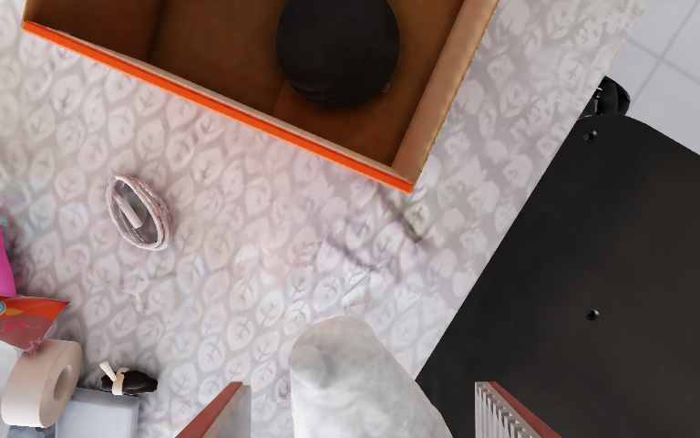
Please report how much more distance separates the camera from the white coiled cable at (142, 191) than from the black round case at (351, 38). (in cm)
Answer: 4.7
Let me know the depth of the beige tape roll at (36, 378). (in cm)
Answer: 27.1
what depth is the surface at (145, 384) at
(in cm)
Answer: 31.5
